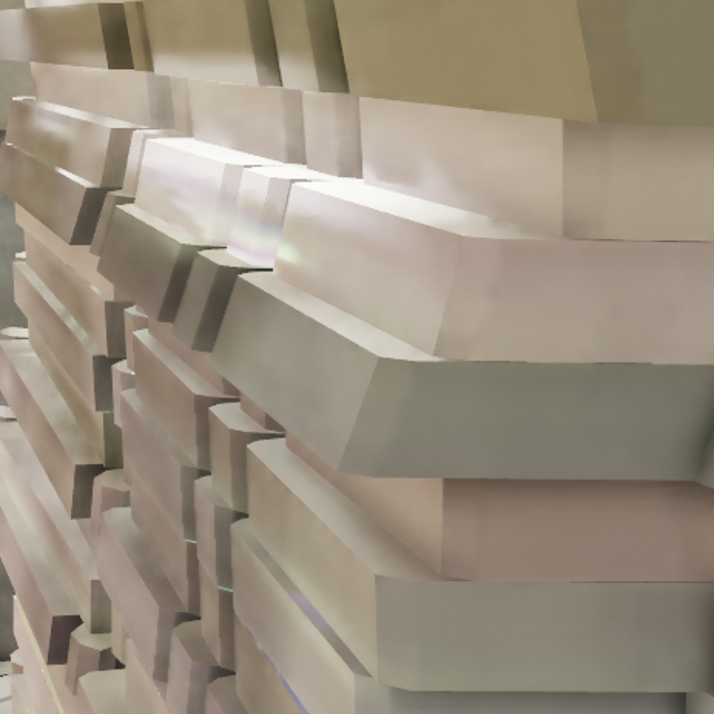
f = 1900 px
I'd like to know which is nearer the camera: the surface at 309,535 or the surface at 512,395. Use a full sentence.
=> Between the surface at 512,395 and the surface at 309,535, the nearer to the camera turns out to be the surface at 512,395.
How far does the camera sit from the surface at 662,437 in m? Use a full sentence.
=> Judging by eye, the surface at 662,437 is 0.266 m from the camera.
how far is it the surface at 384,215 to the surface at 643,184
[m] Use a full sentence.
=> Measured in 3D, the distance from the surface at 384,215 to the surface at 643,184 is 0.049 m.
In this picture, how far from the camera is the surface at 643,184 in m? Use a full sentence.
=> The camera sees the surface at 643,184 at a depth of 0.252 m.
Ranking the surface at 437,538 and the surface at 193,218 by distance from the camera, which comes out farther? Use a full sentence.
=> Comparing the surface at 437,538 with the surface at 193,218, the object at greater depth is the surface at 193,218.
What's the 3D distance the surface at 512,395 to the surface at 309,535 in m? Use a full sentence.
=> Measured in 3D, the distance from the surface at 512,395 to the surface at 309,535 is 0.068 m.
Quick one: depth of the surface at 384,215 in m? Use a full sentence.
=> In this image, the depth of the surface at 384,215 is roughly 0.288 m.
